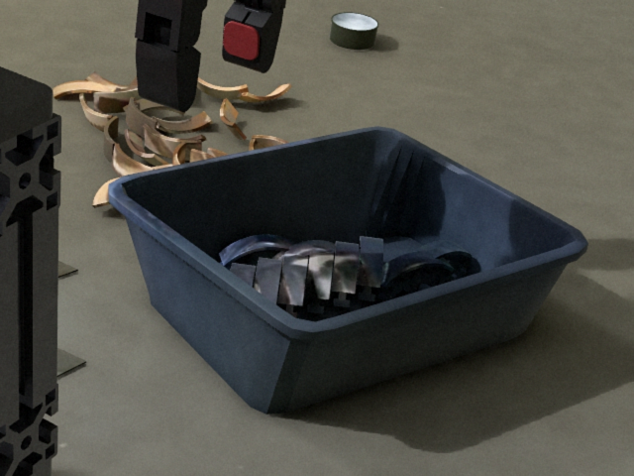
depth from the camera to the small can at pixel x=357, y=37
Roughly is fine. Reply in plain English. 158 centimetres, roughly.
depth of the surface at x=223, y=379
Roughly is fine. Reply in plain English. 98 centimetres, roughly.
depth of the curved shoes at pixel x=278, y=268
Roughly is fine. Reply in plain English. 105 centimetres, roughly.
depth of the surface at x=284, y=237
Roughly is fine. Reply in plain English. 113 centimetres, roughly.
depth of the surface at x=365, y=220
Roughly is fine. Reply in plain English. 117 centimetres, roughly.
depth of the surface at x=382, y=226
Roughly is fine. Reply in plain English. 118 centimetres, roughly.
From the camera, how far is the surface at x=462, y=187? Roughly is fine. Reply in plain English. The camera is 113 centimetres from the surface at x=462, y=187.
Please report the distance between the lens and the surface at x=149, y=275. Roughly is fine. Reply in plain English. About 104 centimetres from the camera.
